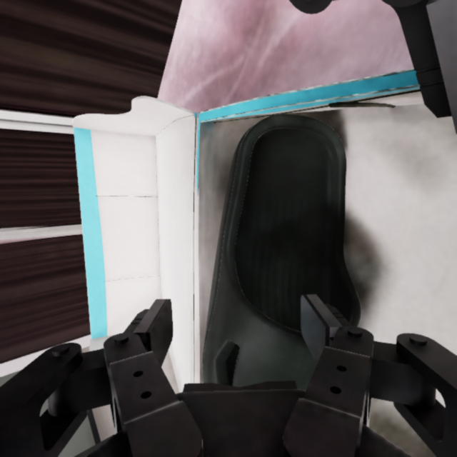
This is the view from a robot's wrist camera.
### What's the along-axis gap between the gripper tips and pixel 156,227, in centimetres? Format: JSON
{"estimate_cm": 26.2}

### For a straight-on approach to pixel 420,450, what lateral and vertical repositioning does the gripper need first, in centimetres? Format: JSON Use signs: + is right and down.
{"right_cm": 13.1, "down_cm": 12.0}

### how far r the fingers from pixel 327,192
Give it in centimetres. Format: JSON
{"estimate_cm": 13.3}

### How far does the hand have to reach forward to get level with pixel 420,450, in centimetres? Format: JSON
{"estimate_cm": 4.2}

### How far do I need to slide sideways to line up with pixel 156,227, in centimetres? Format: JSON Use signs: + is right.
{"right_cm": -10.7}

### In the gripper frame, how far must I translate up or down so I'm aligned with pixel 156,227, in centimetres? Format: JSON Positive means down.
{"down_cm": -0.9}

